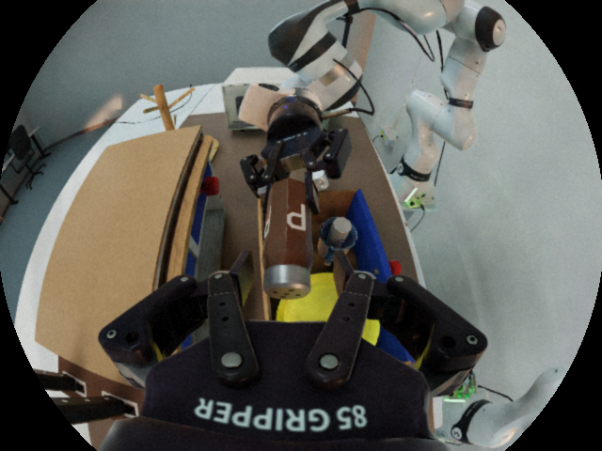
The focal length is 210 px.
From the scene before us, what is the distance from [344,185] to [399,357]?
460 millimetres

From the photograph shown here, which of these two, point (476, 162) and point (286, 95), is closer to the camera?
point (286, 95)

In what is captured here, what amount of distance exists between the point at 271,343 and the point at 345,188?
558mm

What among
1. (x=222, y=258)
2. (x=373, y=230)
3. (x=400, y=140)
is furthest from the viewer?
(x=400, y=140)

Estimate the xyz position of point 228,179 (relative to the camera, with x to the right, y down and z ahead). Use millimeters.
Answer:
(-209, -131, 566)

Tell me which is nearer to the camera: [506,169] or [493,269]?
[506,169]

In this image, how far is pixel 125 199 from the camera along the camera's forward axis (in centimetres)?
20.6

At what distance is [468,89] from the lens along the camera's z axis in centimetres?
33.8

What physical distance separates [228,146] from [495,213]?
1.158 meters

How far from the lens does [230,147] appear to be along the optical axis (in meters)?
0.651

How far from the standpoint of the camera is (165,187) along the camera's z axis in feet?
0.725

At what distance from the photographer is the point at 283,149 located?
22.8cm

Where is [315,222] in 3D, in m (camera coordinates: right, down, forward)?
(0.035, -0.008, 0.501)

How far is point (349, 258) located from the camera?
45.3 cm

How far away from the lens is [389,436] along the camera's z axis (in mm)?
26

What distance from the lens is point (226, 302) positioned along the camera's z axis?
0.070m
